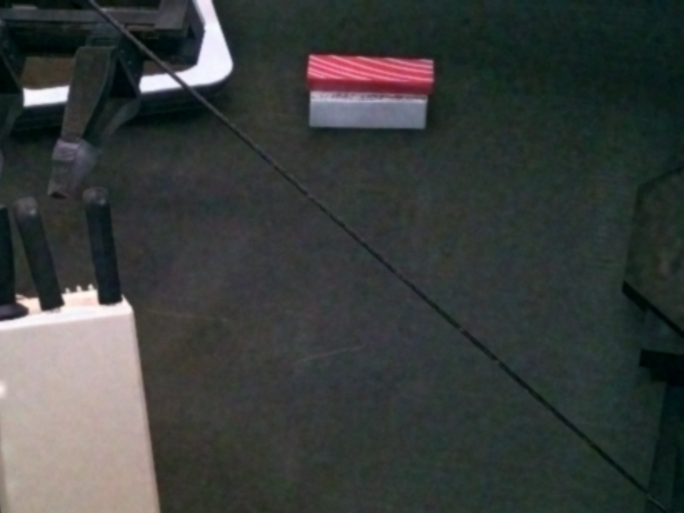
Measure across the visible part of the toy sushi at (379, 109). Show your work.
Physical size ≈ 7.0 cm
Opposite edges: (310, 109), (426, 109)
Apparent size = 426 − 310 = 116 px
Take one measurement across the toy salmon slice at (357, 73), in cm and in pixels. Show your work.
Physical size ≈ 7.6 cm
Opposite edges: (307, 72), (434, 77)
Apparent size = √((434 − 307)² + (77 − 72)²) = 127 px
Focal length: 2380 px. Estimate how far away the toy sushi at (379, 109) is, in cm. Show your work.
Depth = focal length × physical size / apparent size = 2380 × 7.0 / 116 = 143.6 cm
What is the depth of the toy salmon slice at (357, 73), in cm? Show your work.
Depth = focal length × physical size / apparent size = 2380 × 7.6 / 127 = 142.4 cm
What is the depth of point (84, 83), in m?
1.237
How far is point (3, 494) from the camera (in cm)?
115.7
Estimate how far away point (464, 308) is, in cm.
133.0
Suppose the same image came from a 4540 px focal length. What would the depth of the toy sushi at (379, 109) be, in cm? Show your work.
Depth = focal length × physical size / apparent size = 4540 × 7.0 / 116 = 274.0 cm
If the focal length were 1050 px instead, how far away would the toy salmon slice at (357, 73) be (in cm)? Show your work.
Depth = focal length × physical size / apparent size = 1050 × 7.6 / 127 = 62.8 cm
